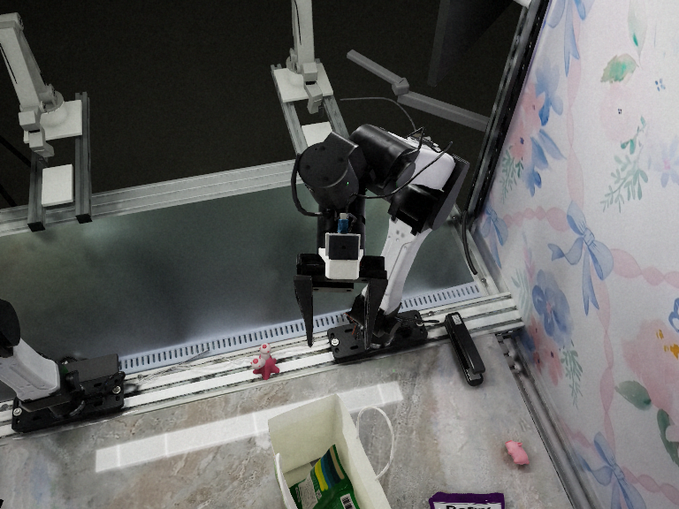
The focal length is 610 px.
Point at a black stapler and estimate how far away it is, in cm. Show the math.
Pixel: (471, 364)
Endpoints: (451, 312), (480, 385)
Span in pixels = sqrt((480 - 451)^2 + (385 - 312)^2) = 79 px
Real span: about 15.8 cm
Depth = focal length * real span / span in pixels = 610 * 15.8 / 79 = 122.0 cm
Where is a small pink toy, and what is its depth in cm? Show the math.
Pixel: (517, 458)
Endpoints: (511, 440), (521, 464)
Span in pixels = sqrt((521 - 511)^2 + (464 - 440)^2) = 26 px
Real span: about 4.5 cm
Depth = focal length * real span / span in pixels = 610 * 4.5 / 26 = 105.6 cm
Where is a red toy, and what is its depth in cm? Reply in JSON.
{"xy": [268, 364], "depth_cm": 120.0}
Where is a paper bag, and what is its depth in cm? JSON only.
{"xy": [292, 459], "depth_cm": 106.2}
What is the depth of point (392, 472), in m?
1.104
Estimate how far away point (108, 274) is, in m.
1.349
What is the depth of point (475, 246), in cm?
141.5
